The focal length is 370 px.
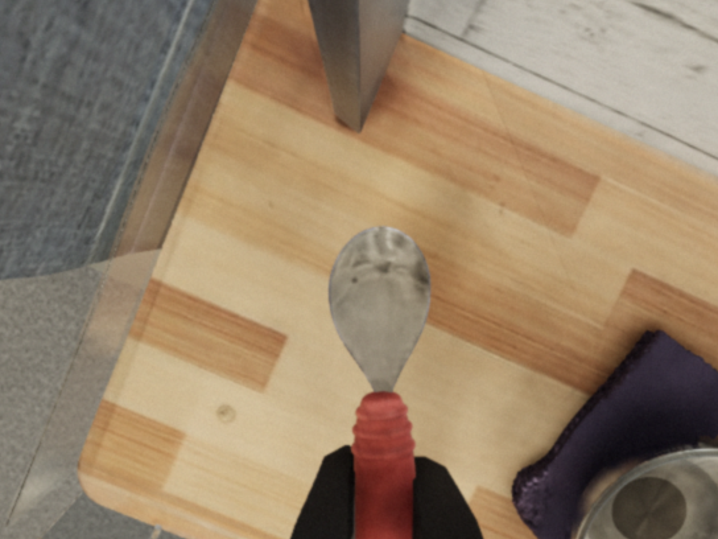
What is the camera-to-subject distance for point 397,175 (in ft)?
0.52

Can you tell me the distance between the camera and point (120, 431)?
0.597ft

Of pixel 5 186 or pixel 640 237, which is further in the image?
pixel 640 237

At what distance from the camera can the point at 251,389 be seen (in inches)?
6.96

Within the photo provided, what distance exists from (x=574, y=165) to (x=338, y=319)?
0.12 m

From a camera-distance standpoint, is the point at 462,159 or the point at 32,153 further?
the point at 462,159

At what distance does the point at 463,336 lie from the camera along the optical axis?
0.556ft

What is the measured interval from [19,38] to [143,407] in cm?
14.8

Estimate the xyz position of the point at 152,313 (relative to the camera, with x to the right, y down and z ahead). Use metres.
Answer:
(-0.092, 0.019, 0.173)

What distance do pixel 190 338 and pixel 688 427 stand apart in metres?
0.22

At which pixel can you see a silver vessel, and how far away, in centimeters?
(635,513), 17.0 centimeters

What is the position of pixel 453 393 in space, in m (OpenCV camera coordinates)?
(0.044, 0.056, 0.174)

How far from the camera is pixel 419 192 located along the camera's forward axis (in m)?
0.16

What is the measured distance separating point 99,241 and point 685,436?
10.56 inches

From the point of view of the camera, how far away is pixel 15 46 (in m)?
0.10

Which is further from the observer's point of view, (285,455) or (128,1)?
(285,455)

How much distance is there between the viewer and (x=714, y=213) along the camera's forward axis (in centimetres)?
15.7

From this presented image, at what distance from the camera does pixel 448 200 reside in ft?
0.53
